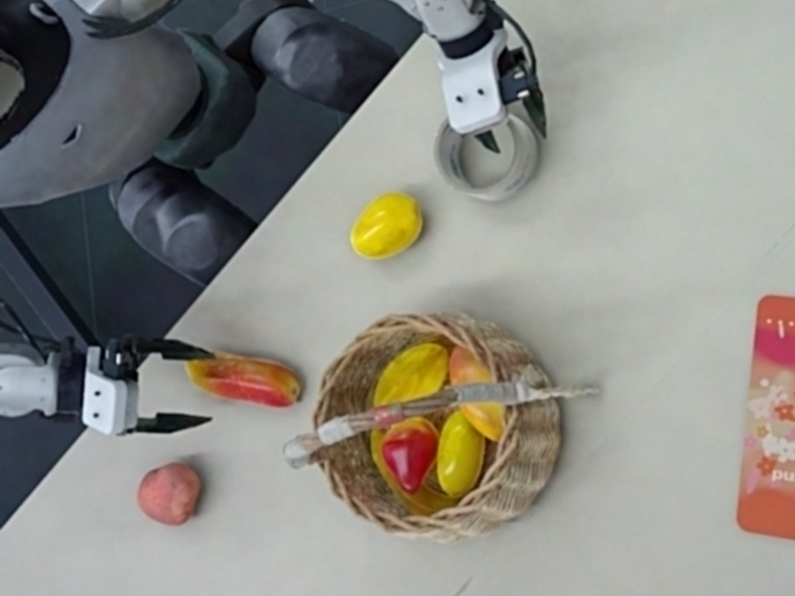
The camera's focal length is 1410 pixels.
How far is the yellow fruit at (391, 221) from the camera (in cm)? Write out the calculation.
Actual size ~ 7.3 cm
Endpoints: (359, 254), (414, 199)
Size in pixels = sqrt((414 - 359)**2 + (254 - 199)**2) = 78 px
Depth = focal length * actual size / size in pixels = 1410 * 7.3 / 78 = 132.0 cm
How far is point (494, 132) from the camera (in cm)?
135.0
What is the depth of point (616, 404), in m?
1.28
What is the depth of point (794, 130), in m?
1.25
